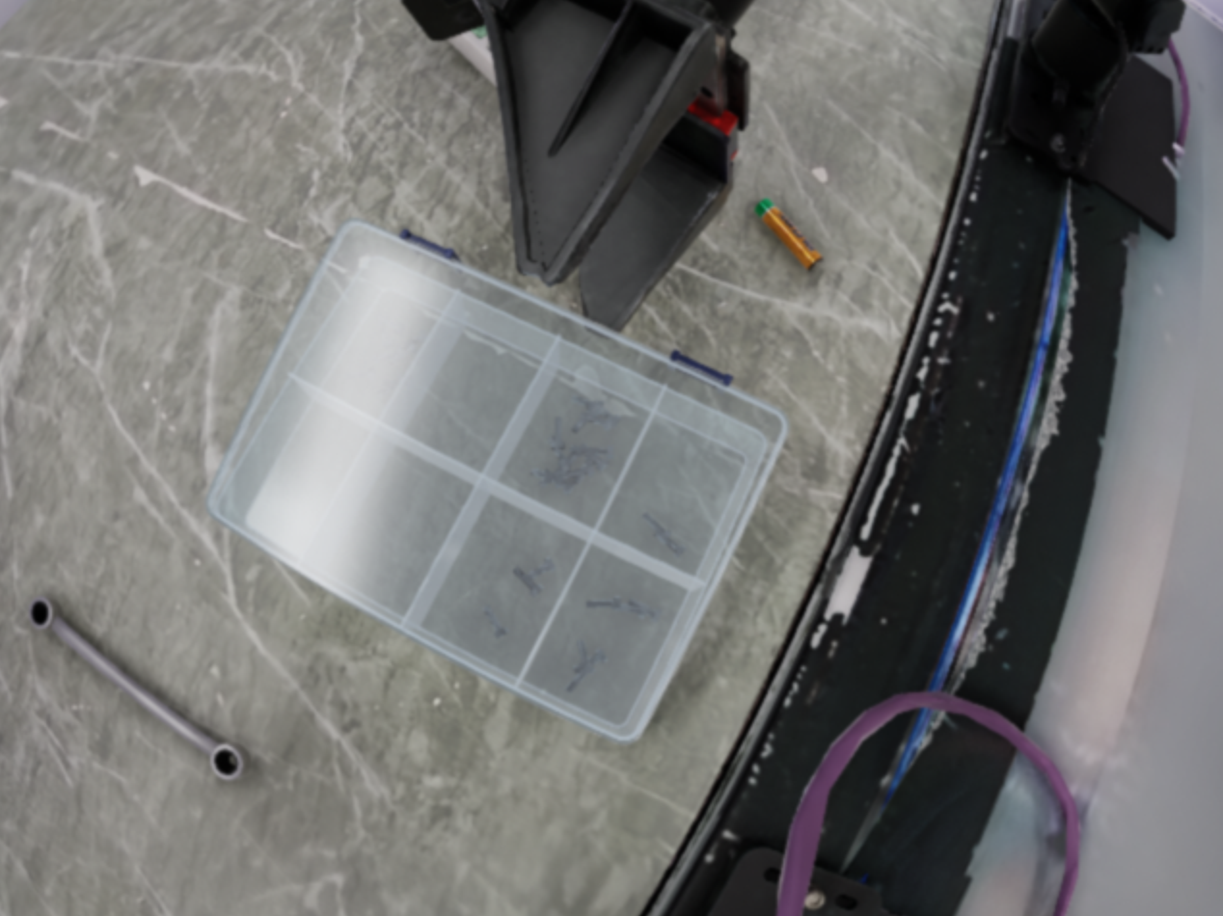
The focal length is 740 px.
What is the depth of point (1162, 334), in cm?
35.6
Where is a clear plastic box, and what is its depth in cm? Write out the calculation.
Location: (481, 456)
Endpoints: (410, 640), (573, 312)
Span in pixels = √((573 - 410)² + (640 - 312)²) = 366 px
True span ≈ 13.5 cm
Distance = focal length · true span / span in pixels = 740 · 13.5 / 366 = 27.3 cm
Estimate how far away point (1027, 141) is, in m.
0.381
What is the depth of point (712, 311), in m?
0.347
